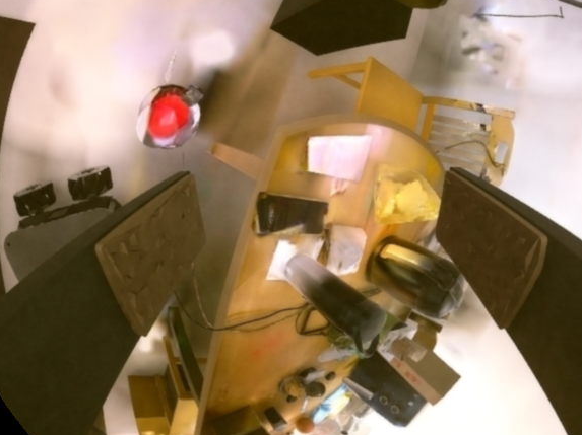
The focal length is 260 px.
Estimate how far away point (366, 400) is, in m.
0.73
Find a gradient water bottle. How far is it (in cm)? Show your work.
Pixel: (317, 279)
Edge pixels: (309, 302), (333, 272)
Size in pixels = √((333 − 309)² + (302 − 272)²) = 38 px
Physical size ≈ 6.7 cm
Depth = focal length × physical size / size in pixels = 260 × 6.7 / 38 = 45.8 cm
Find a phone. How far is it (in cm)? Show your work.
Pixel: (291, 209)
Edge pixels: (287, 234), (293, 195)
Size in pixels = √((293 − 287)² + (234 − 195)²) = 39 px
Physical size ≈ 7.2 cm
Depth = focal length × physical size / size in pixels = 260 × 7.2 / 39 = 48.0 cm
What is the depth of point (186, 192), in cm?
7.1
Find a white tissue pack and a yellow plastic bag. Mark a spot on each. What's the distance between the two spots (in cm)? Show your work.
White tissue pack: pixel (351, 254), depth ≈ 51.8 cm
Yellow plastic bag: pixel (391, 194), depth ≈ 50.6 cm
Difference in the image plane ≈ 14.3 cm
Depth difference = 51.8 − 50.6 = 1.2 cm
Distance = √(difference in the image plane² + depth difference²) = √(14.3² + 1.2²) = 14.4 cm
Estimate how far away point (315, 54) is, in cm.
123.6
